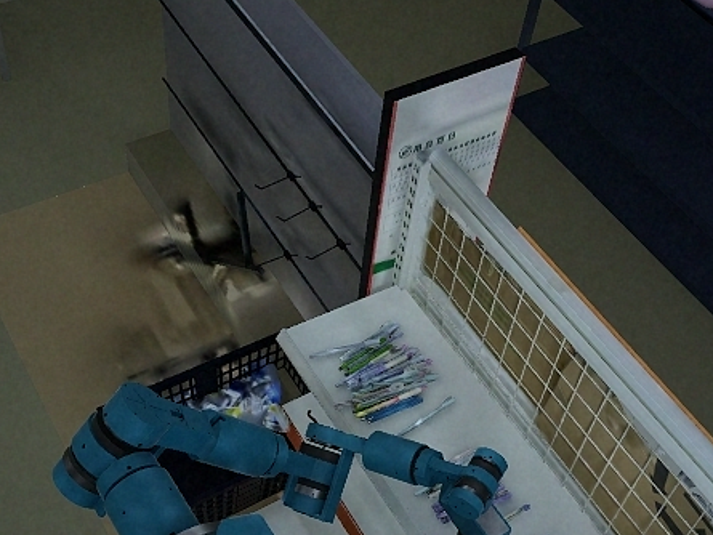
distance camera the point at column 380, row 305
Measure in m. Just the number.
2.25
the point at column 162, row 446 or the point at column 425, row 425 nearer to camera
point at column 162, row 446
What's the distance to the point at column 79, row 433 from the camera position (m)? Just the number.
1.51
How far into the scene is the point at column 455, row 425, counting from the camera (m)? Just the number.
2.07
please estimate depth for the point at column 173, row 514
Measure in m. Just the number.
1.42
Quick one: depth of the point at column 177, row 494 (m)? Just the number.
1.45
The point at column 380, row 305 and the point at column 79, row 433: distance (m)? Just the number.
0.89
